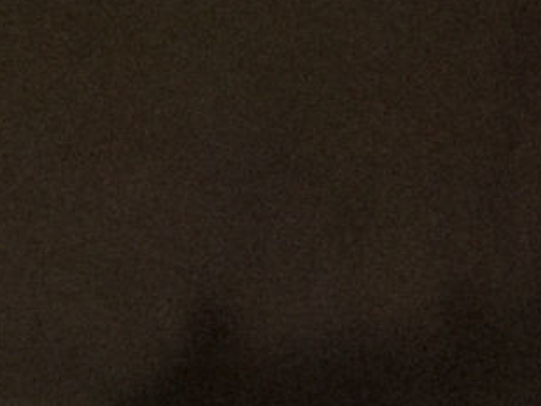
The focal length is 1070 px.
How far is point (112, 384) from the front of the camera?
1.409 ft

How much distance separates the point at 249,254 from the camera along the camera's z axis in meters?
0.505

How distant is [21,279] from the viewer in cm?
38.8

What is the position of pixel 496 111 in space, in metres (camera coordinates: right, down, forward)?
(0.145, -0.059, 0.725)

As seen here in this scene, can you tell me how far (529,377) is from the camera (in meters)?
0.780

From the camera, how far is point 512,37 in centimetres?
74.3

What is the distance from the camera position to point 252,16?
19.85 inches

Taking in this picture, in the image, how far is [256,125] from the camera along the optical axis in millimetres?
508

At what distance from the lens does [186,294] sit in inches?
18.39

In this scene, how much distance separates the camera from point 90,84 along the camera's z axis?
1.367 ft
